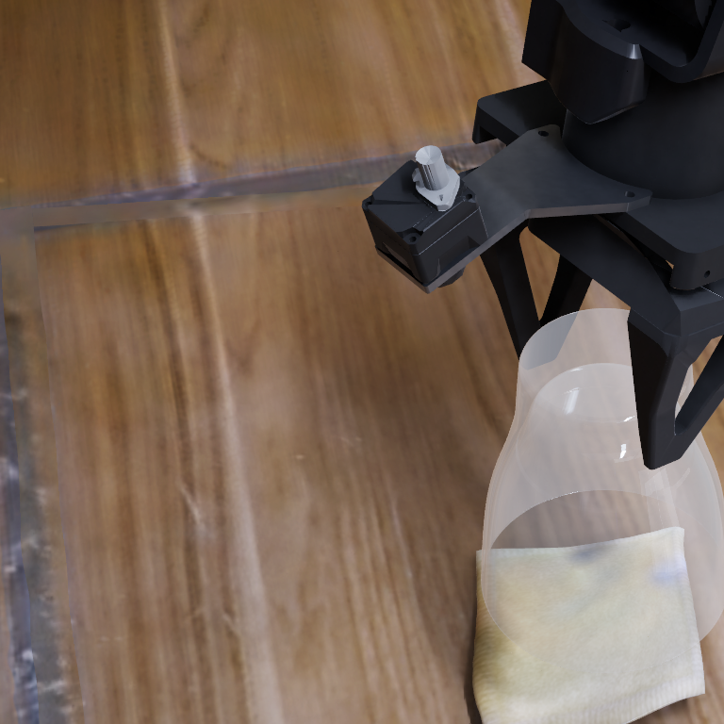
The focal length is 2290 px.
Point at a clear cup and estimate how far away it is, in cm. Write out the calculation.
Position in the image: (596, 565)
Endpoints: (605, 308), (605, 674)
Size in pixels = 674 − 308 = 366 px
Real size ≈ 12.8 cm
Distance from the camera = focal length × real size / size in pixels = 2290 × 12.8 / 366 = 80.1 cm
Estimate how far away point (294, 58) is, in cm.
115.1
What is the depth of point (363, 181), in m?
1.08
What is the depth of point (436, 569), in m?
0.91
